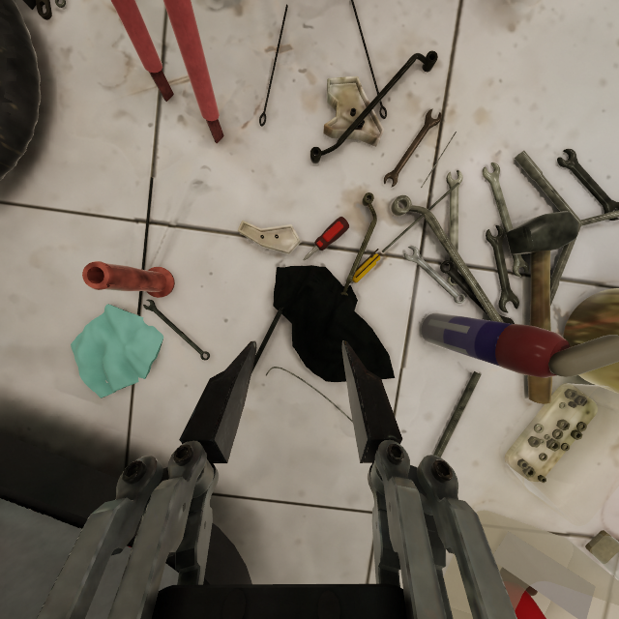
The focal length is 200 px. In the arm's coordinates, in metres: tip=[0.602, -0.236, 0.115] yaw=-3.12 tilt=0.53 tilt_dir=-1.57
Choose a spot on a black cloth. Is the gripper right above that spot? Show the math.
Black cloth: at (305, 287)
Going straight down, the gripper lands at: (303, 318)
Error right in the image ~ 0.003 m
Error up in the image ~ 0.042 m
Image right, in the arm's axes = (cos(yaw), sin(yaw)) = (cos(-3.12), sin(-3.12)) = (-1.000, -0.022)
Image up, in the arm's axes = (-sin(yaw), cos(yaw)) = (0.022, -1.000)
Move = error right * image right + error up * image up = 0.003 * (-1.000, -0.022) + 0.042 * (0.022, -1.000) = (-0.002, -0.042) m
Target = tip + move = (0.602, -0.236) + (-0.002, -0.042) = (0.600, -0.278) m
Distance to move = sqrt((-0.002)**2 + (-0.042)**2) = 0.042 m
Lined up (within 0.02 m)? 0.042 >= 0.02, so no
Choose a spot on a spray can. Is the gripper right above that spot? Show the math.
Spray can: at (483, 338)
Going straight down, the gripper lands at: (303, 318)
Error right in the image ~ 0.190 m
Error up in the image ~ -0.015 m
Image right, in the arm's axes = (cos(yaw), sin(yaw)) = (cos(-3.12), sin(-3.12)) = (-1.000, -0.022)
Image up, in the arm's axes = (-sin(yaw), cos(yaw)) = (0.022, -1.000)
Move = error right * image right + error up * image up = 0.190 * (-1.000, -0.022) + (-0.015) * (0.022, -1.000) = (-0.190, 0.011) m
Target = tip + move = (0.602, -0.236) + (-0.190, 0.011) = (0.412, -0.225) m
Distance to move = sqrt((-0.190)**2 + 0.011**2) = 0.190 m
Lined up (within 0.02 m)? 0.190 >= 0.02, so no
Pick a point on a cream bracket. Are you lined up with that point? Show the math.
Cream bracket: at (283, 242)
Going straight down, the gripper lands at: (303, 318)
Error right in the image ~ -0.027 m
Error up in the image ~ 0.105 m
Image right, in the arm's axes = (cos(yaw), sin(yaw)) = (cos(-3.12), sin(-3.12)) = (-1.000, -0.022)
Image up, in the arm's axes = (-sin(yaw), cos(yaw)) = (0.022, -1.000)
Move = error right * image right + error up * image up = -0.027 * (-1.000, -0.022) + 0.105 * (0.022, -1.000) = (0.029, -0.104) m
Target = tip + move = (0.602, -0.236) + (0.029, -0.104) = (0.631, -0.340) m
Distance to move = sqrt(0.029**2 + (-0.104)**2) = 0.108 m
Lined up (within 0.02 m)? 0.108 >= 0.02, so no
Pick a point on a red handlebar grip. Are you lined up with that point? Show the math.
Red handlebar grip: at (97, 274)
Going straight down, the gripper lands at: (303, 318)
Error right in the image ~ -0.210 m
Error up in the image ~ 0.054 m
Image right, in the arm's axes = (cos(yaw), sin(yaw)) = (cos(-3.12), sin(-3.12)) = (-1.000, -0.022)
Image up, in the arm's axes = (-sin(yaw), cos(yaw)) = (0.022, -1.000)
Move = error right * image right + error up * image up = -0.210 * (-1.000, -0.022) + 0.054 * (0.022, -1.000) = (0.211, -0.049) m
Target = tip + move = (0.602, -0.236) + (0.211, -0.049) = (0.813, -0.285) m
Distance to move = sqrt(0.211**2 + (-0.049)**2) = 0.217 m
Lined up (within 0.02 m)? 0.217 >= 0.02, so no
